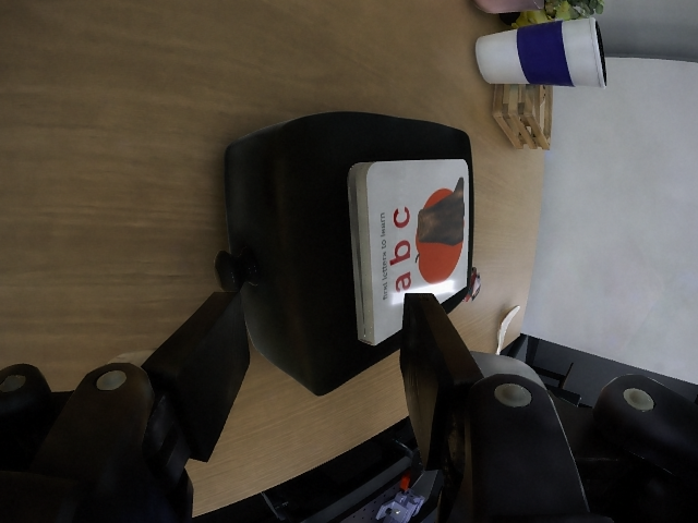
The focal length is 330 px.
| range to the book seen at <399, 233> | 16.3 cm. |
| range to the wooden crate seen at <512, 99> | 37.3 cm. |
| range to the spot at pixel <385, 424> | 34.3 cm. |
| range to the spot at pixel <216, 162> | 17.0 cm. |
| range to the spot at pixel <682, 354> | 43.6 cm. |
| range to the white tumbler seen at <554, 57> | 27.3 cm. |
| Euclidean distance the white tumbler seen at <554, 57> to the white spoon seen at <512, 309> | 39.3 cm. |
